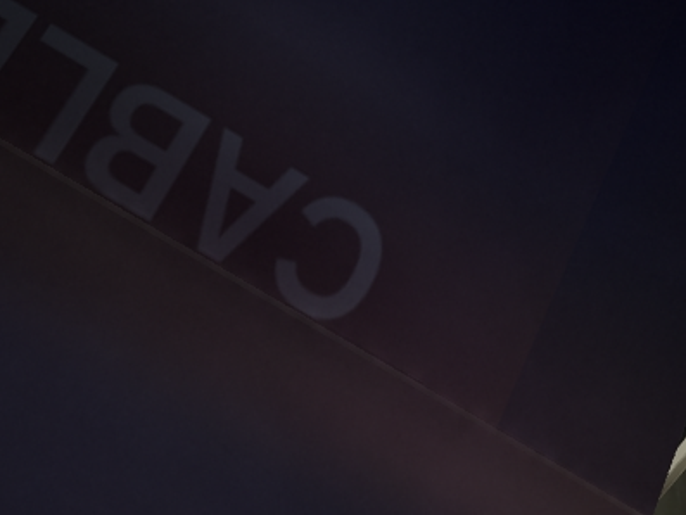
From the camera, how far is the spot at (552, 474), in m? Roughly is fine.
0.24 m
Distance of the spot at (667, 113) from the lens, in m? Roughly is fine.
0.26 m
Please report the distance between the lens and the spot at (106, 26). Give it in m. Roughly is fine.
0.23 m
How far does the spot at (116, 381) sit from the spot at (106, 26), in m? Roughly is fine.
0.06 m
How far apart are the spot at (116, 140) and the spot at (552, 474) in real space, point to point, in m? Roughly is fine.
0.09 m
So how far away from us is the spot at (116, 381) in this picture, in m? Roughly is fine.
0.24 m
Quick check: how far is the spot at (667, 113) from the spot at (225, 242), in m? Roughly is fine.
0.09 m
